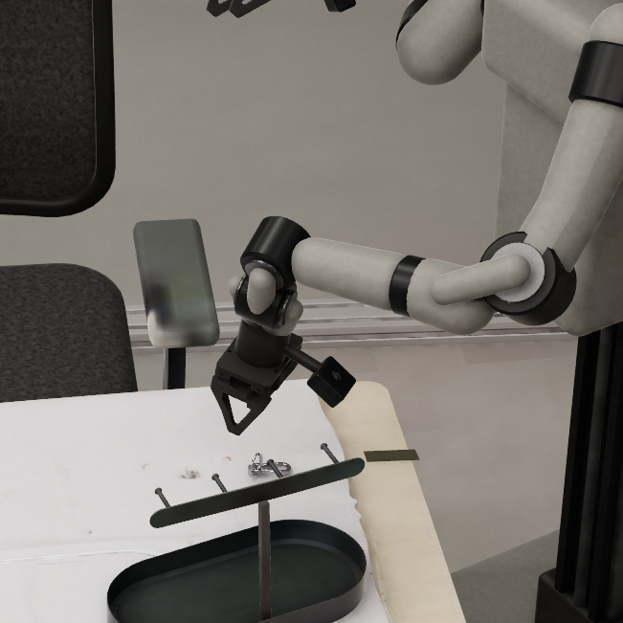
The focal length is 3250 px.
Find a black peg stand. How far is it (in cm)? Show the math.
Pixel: (266, 600)
Endpoints: (107, 594), (344, 531)
Size in the image = sqrt((344 - 107)**2 + (594 - 531)**2) = 245 px
True size ~ 27.8 cm
Depth = focal length * true size / size in the image = 3250 * 27.8 / 245 = 368.8 cm
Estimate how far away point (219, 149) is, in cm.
549.1
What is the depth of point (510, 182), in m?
3.677
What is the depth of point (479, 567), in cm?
426.5
